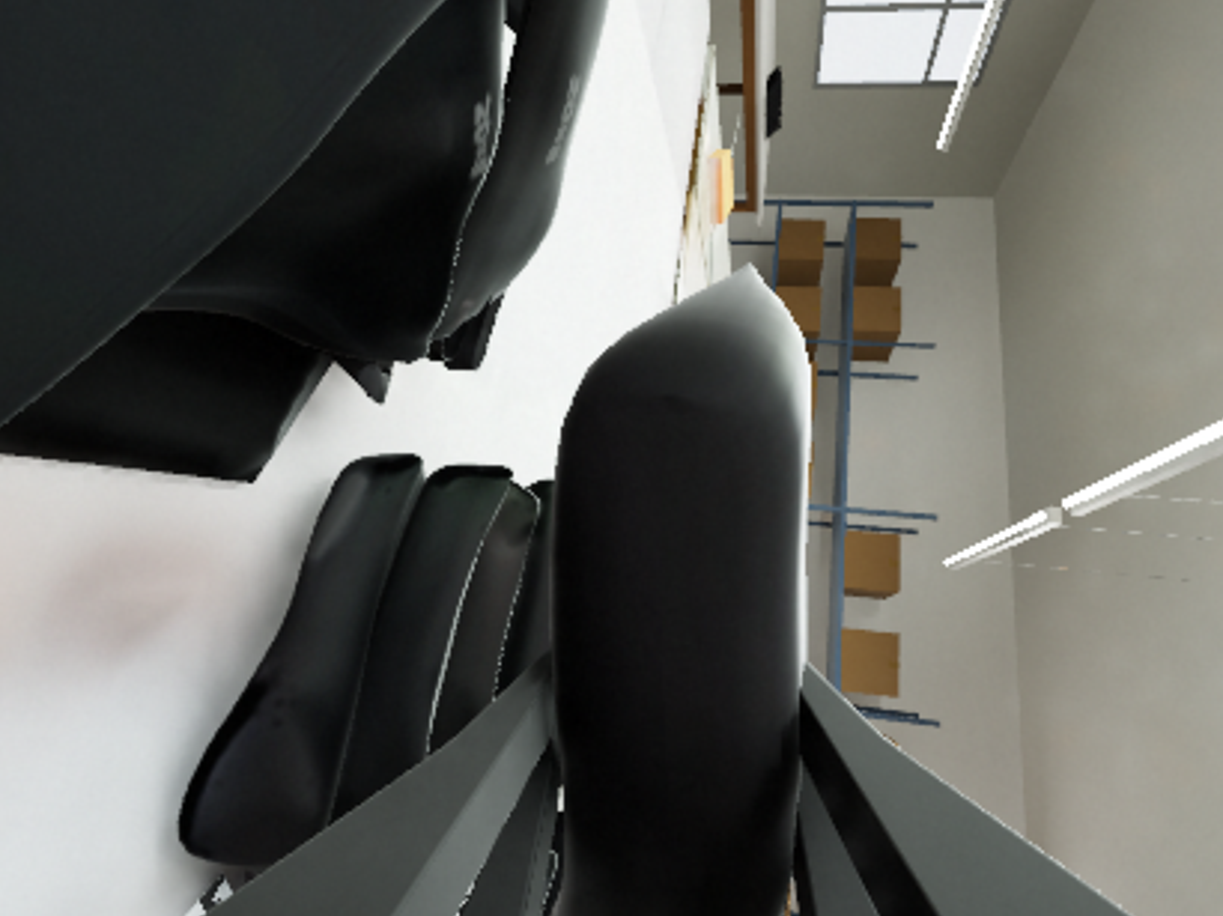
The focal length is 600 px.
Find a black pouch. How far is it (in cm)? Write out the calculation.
Pixel: (711, 699)
Endpoints: (549, 623), (805, 630)
Apparent span = sqrt((805 - 549)**2 + (630 - 623)**2) = 256 px
Physical span ~ 3.7 cm
Depth = focal length * physical span / apparent span = 600 * 3.7 / 256 = 8.7 cm
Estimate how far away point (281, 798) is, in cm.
21.4
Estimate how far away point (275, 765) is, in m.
0.214
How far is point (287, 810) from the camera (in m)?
0.214
